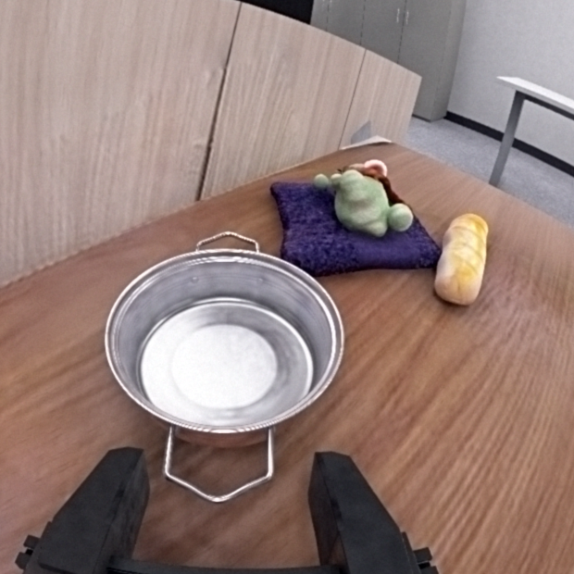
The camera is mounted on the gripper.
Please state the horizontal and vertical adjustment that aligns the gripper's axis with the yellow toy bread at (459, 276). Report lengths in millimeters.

Right: 129 mm / up: 27 mm.

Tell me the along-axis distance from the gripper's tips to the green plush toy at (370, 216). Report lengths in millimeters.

140 mm.

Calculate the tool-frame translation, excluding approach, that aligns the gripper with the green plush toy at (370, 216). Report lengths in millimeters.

Right: 82 mm / up: 55 mm.

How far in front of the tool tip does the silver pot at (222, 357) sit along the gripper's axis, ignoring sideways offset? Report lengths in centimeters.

7.2 cm.

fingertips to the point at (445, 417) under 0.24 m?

Yep.

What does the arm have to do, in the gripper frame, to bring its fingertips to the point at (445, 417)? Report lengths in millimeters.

Right: 98 mm / down: 22 mm / forward: 40 mm.

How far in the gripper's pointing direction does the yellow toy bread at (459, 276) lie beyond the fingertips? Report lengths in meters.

0.102 m.

